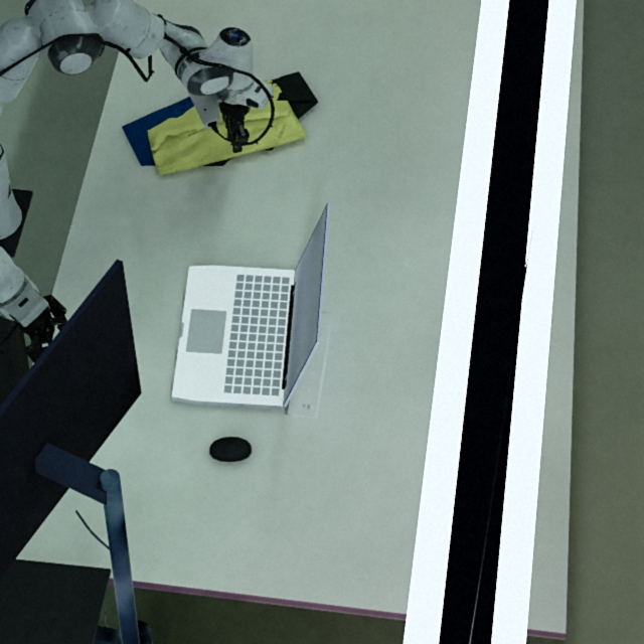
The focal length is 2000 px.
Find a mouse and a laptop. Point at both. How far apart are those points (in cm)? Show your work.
Mouse: at (231, 449), depth ≈ 424.8 cm
Laptop: at (234, 311), depth ≈ 450.4 cm
Difference in the image plane ≈ 29.5 cm
Depth difference = 450.4 - 424.8 = 25.6 cm
Total distance = sqrt(difference in the image plane^2 + depth difference^2) = sqrt(29.5^2 + 25.6^2) = 39.1 cm
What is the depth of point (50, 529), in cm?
414.6
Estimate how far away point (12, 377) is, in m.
5.056
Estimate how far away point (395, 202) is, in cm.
474.3
